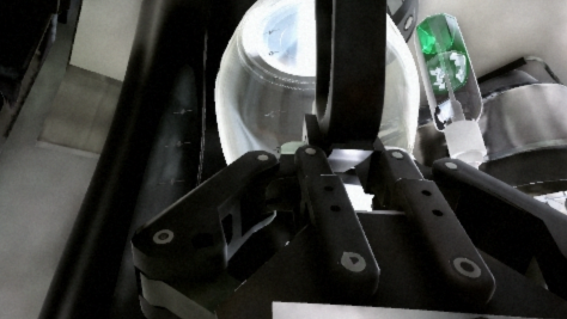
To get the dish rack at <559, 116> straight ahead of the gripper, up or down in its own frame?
Down

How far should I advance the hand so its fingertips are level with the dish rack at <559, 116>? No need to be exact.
Roughly 13 centimetres

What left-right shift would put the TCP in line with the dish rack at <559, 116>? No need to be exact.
23 centimetres to the right

